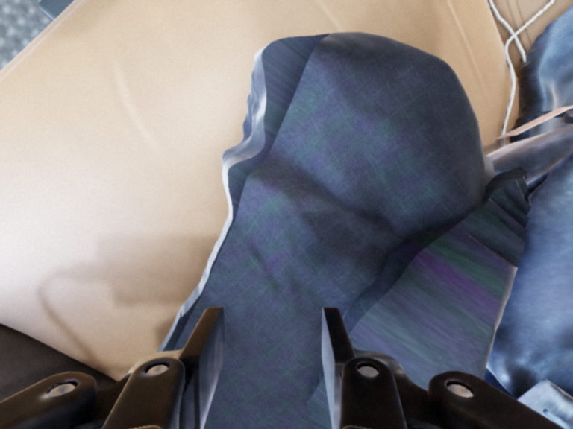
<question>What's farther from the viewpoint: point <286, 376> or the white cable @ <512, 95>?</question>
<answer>The farther one is the white cable @ <512, 95>.</answer>
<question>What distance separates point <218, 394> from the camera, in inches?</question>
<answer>Depth: 5.8 in.</answer>
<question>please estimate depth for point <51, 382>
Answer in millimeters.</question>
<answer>Approximately 61 mm.</answer>
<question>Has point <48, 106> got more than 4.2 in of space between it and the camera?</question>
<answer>yes</answer>
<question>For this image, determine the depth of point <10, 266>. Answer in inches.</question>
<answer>Estimated at 7.5 in.</answer>
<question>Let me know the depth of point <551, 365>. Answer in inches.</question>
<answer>Roughly 6.1 in from the viewpoint.</answer>
